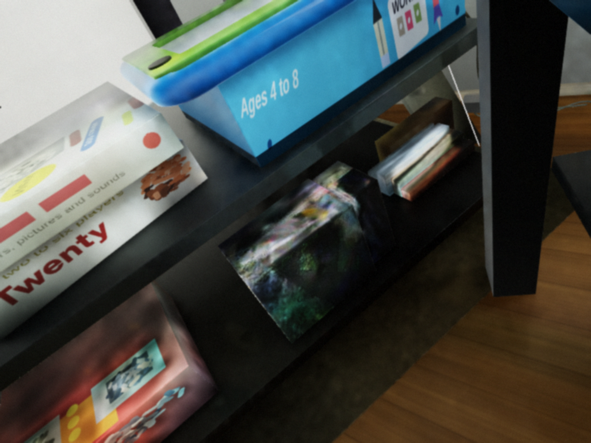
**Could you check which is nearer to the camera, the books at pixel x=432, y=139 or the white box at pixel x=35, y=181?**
The white box

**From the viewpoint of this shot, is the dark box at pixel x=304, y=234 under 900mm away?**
Yep

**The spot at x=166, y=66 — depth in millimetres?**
315mm

